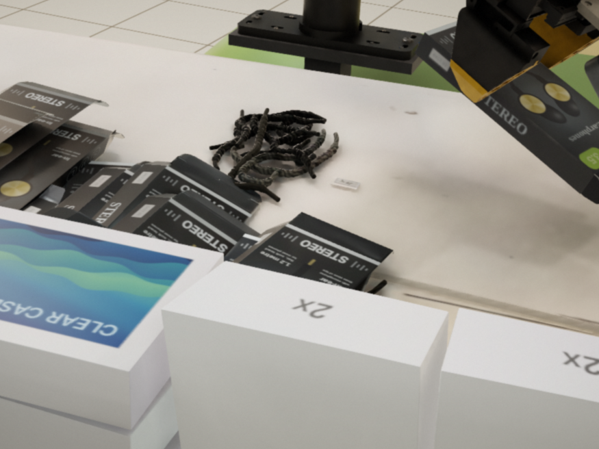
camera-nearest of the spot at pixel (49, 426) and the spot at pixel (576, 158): The spot at pixel (49, 426).
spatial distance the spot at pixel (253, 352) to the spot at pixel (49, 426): 96mm.
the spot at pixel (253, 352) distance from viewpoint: 365mm.
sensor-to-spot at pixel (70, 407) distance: 396mm.
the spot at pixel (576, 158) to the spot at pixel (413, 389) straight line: 406mm.
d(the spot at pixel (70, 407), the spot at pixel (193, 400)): 48mm.
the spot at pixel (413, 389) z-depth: 350mm.
